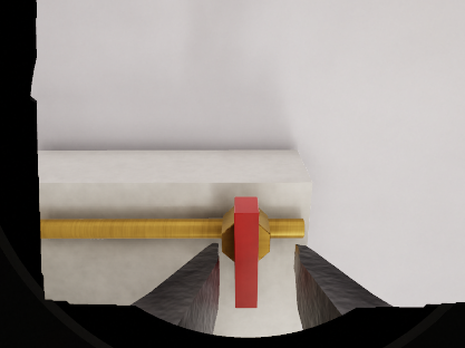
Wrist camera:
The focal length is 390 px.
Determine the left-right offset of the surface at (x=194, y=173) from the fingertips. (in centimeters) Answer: Around 2.6 cm to the left.
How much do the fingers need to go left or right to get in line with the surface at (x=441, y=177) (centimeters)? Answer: 9.5 cm to the right or so.
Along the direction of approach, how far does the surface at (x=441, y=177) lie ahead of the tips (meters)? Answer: Roughly 0.074 m ahead of the tips.
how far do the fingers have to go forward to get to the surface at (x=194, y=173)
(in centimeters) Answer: 3.6 cm along the approach axis.
